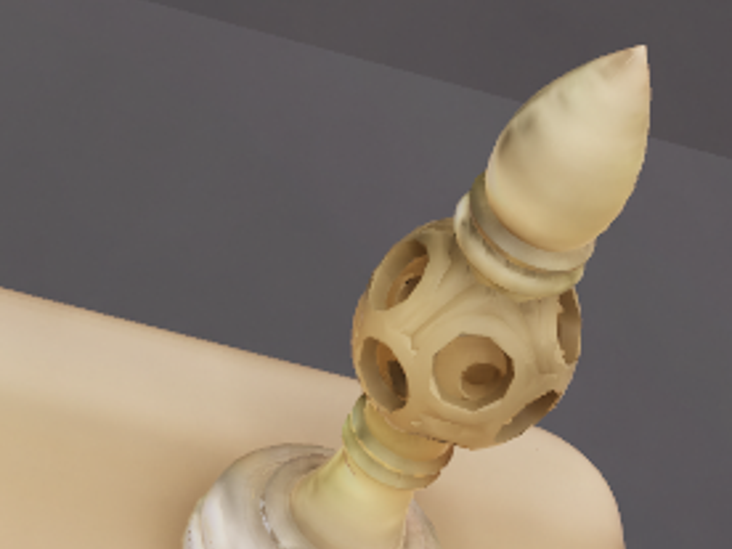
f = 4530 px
Question: Give an estimate of the distance between the spot at pixel (677, 308) and the spot at pixel (624, 253). (Unit: m) Format: JSON
Answer: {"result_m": 0.04}

Question: From where this photo was taken, how far away is the spot at pixel (624, 253) in m? Format: JSON
Answer: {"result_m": 2.15}

Question: What's the z-distance of the spot at pixel (690, 62) from the camera in m? Format: JSON
Answer: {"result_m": 2.27}

Question: Give me the depth of the spot at pixel (393, 287). (Unit: m) Format: JSON
Answer: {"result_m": 0.50}

Question: How do the spot at pixel (186, 194) and the spot at pixel (481, 354) compare, which is closer to the camera? Format: JSON
Answer: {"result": "spot at pixel (481, 354)"}

Question: Can you tell how far the spot at pixel (730, 425) is from the camera in m? Format: JSON
Answer: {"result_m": 2.11}

Question: So is the spot at pixel (677, 308) further from the camera than 3 meters, would you say? Format: JSON
Answer: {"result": false}

Question: how far is the spot at pixel (186, 194) from the spot at pixel (481, 354) in real life
(Unit: m) Format: JSON
Answer: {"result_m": 1.56}

